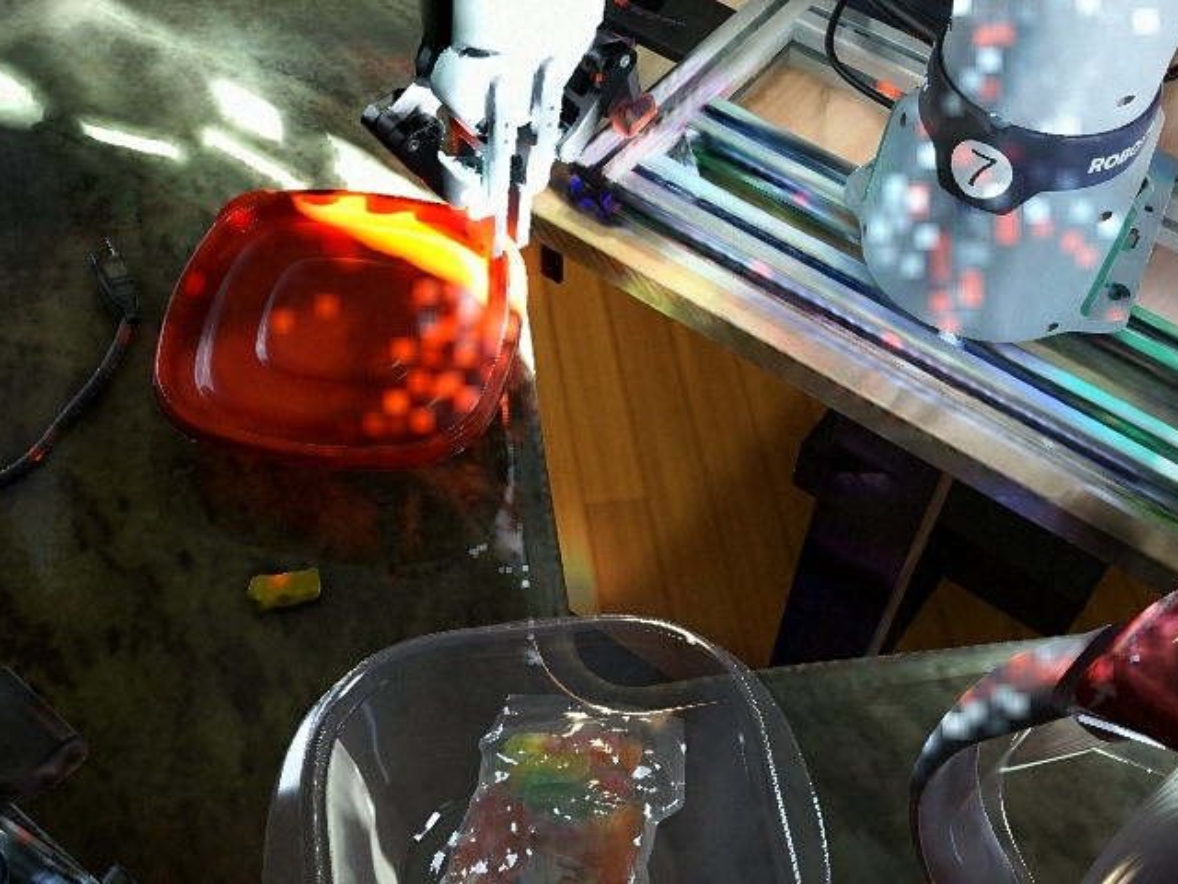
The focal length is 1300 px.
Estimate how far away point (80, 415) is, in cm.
60.5
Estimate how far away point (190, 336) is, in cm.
58.7
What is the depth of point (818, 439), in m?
1.518
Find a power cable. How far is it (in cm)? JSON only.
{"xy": [126, 306], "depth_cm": 62.7}
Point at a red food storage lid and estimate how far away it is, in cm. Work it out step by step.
Pixel: (306, 301)
Opposite edges: (169, 301), (515, 358)
Span in the image = √((515 − 169)² + (358 − 301)²) = 351 px
Physical span ≈ 15.9 cm
Depth = focal length × physical span / span in the image = 1300 × 15.9 / 351 = 58.9 cm
